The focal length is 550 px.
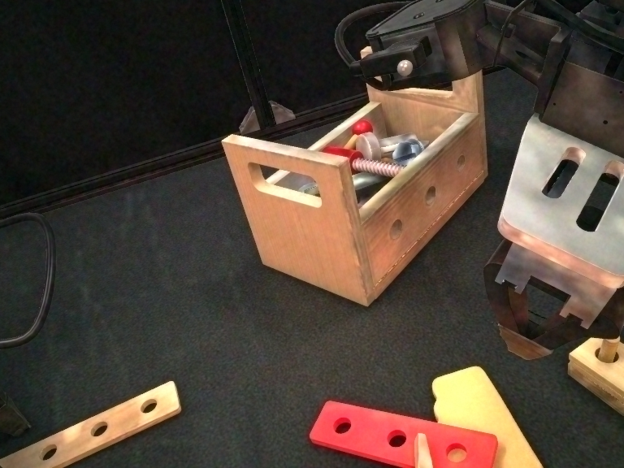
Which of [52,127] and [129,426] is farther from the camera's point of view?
[52,127]

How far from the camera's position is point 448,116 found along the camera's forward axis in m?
0.52

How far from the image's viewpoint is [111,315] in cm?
49.7

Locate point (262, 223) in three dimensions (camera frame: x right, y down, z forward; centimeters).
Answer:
(-4.2, -0.9, 46.5)

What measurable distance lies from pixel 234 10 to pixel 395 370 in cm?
45.8

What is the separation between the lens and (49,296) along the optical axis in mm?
271

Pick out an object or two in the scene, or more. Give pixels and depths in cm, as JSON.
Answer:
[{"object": "small block", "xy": [610, 401], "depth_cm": 31.9}, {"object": "wooden toolbox", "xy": [383, 226], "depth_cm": 41.8}]

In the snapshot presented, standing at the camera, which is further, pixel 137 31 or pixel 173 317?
pixel 137 31

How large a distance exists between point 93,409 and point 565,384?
1.082 ft

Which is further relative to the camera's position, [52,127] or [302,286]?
[52,127]

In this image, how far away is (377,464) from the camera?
1.065ft

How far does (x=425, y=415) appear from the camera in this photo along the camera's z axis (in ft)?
1.13

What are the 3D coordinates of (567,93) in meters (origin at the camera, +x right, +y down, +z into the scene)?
(0.096, -0.052, 0.205)

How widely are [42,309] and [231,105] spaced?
1.595 ft

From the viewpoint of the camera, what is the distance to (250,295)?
47.7cm

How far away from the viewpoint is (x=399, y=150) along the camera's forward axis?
1.570ft

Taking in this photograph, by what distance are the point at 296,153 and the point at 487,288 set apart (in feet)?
0.63

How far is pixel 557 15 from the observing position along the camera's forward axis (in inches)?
7.90
